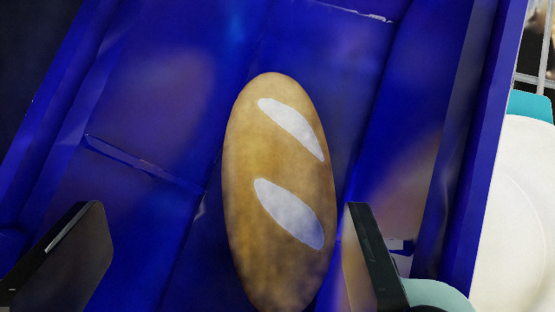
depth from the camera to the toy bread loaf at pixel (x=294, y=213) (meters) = 0.177
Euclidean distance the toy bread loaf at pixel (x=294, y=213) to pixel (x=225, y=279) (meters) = 0.074
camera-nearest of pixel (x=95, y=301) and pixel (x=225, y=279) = pixel (x=95, y=301)
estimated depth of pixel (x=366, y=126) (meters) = 0.234
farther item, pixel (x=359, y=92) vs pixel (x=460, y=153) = pixel (x=359, y=92)
